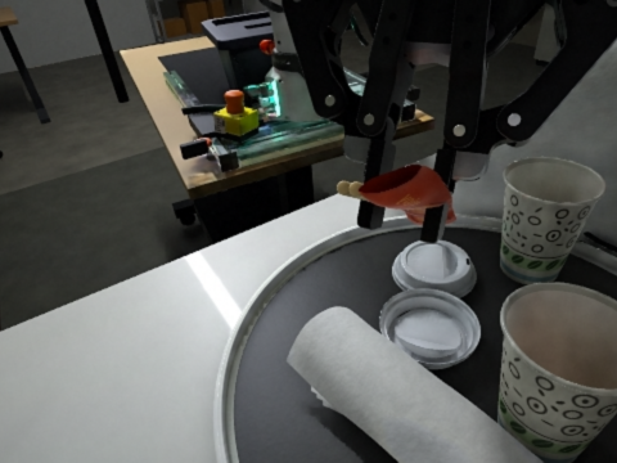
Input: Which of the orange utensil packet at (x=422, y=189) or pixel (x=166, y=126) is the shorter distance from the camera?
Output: Pretty sure it's the orange utensil packet at (x=422, y=189).
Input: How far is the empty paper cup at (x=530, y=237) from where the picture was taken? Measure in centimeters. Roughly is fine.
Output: 42 cm, roughly.
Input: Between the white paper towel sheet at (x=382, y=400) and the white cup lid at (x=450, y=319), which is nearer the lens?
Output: It looks like the white paper towel sheet is nearer.
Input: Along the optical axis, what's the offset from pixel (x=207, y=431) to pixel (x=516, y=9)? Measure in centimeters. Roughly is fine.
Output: My estimate is -23 cm.
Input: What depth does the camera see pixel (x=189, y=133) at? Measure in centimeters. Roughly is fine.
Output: Depth: 109 cm.
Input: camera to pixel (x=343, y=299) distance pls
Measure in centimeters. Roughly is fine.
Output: 47 cm.
